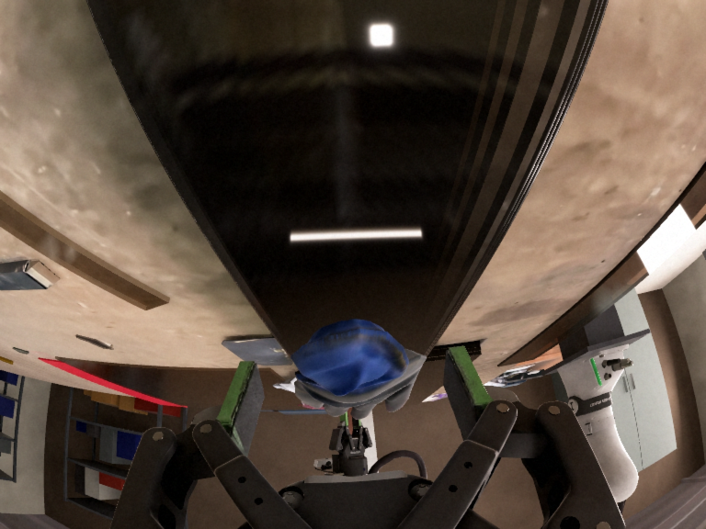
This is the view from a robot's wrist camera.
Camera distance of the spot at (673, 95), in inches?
3.7 in.
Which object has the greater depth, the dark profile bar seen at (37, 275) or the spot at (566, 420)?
The dark profile bar seen at (37, 275).
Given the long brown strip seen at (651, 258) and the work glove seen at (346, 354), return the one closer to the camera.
The work glove.
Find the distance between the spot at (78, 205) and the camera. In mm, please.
142 mm.
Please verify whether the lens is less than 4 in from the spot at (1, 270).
No.
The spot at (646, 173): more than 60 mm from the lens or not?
Yes.
